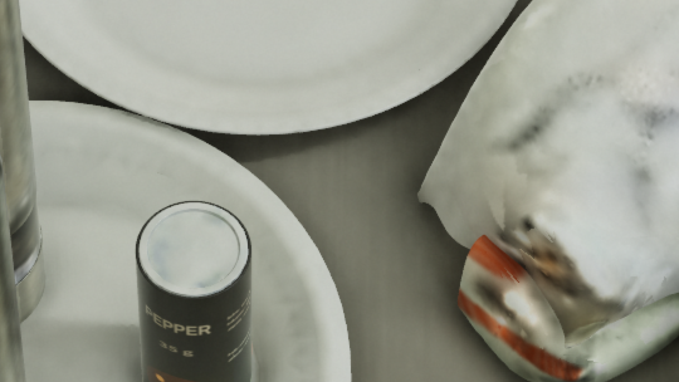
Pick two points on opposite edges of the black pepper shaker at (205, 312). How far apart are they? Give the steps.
True span: about 4.0 cm
Endpoints: (138, 312), (251, 312)
Span in pixels = 251 - 138 = 113 px
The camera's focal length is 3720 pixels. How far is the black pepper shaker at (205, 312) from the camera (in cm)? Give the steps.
Distance from the camera = focal length * true span / span in pixels = 3720 * 4.0 / 113 = 131.7 cm
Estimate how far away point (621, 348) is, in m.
1.35
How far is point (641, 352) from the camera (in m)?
1.36
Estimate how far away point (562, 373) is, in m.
1.35
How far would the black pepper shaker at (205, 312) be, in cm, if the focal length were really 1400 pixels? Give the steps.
Distance from the camera = focal length * true span / span in pixels = 1400 * 4.0 / 113 = 49.6 cm
